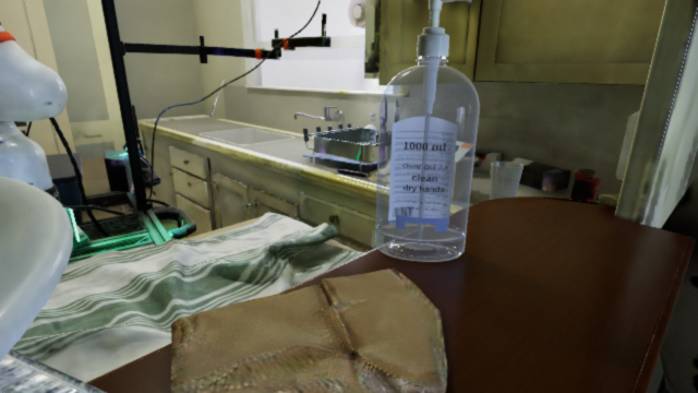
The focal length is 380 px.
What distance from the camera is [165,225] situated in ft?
3.548

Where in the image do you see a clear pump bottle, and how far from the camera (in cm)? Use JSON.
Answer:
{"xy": [444, 99], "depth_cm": 35.7}

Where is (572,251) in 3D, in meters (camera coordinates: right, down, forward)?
(0.259, 0.064, 0.444)

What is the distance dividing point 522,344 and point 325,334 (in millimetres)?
151

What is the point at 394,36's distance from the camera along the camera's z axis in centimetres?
88.7

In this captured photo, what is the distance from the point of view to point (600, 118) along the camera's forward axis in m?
1.213

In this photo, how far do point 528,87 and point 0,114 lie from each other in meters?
1.437

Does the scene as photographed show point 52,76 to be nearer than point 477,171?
Yes

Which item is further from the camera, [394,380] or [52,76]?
[52,76]

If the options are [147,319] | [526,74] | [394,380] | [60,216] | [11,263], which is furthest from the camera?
[526,74]

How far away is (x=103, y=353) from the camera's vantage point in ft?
1.539

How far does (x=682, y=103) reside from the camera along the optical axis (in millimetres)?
568

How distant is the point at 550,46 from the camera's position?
101.0 cm

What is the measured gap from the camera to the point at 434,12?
1.181 feet

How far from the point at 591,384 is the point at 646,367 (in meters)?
0.051

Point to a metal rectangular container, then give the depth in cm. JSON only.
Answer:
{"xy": [345, 150], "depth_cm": 143.3}

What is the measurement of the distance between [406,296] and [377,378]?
0.103 metres

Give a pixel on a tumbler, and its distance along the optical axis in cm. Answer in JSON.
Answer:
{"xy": [500, 188], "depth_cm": 102.9}

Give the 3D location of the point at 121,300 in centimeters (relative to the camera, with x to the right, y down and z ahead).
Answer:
(-35.6, 16.3, 59.9)

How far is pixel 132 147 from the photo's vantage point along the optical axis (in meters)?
1.035
